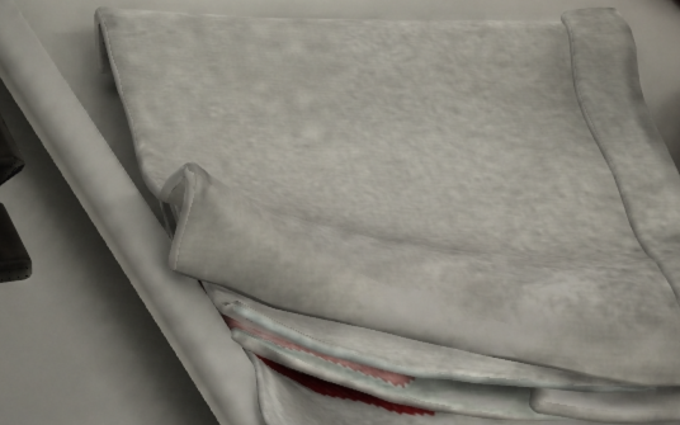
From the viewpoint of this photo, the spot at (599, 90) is 85.4 cm away.
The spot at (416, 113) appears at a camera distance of 83.7 cm.
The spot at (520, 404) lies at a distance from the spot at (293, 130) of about 9.8 cm.
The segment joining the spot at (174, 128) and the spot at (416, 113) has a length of 6.7 cm.
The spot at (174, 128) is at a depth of 81.0 cm.
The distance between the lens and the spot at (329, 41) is 85.3 cm.
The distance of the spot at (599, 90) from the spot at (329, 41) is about 7.2 cm.
